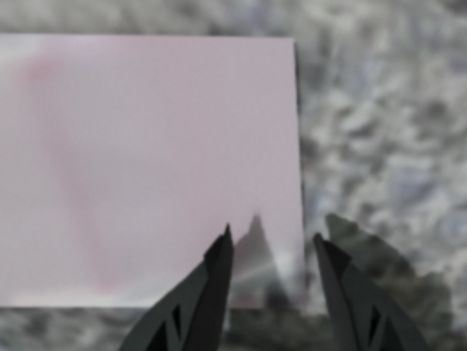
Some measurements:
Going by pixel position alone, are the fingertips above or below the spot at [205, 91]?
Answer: Below
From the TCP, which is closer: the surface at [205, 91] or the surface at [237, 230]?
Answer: The surface at [237, 230]
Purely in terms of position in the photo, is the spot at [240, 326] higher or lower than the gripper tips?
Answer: Lower
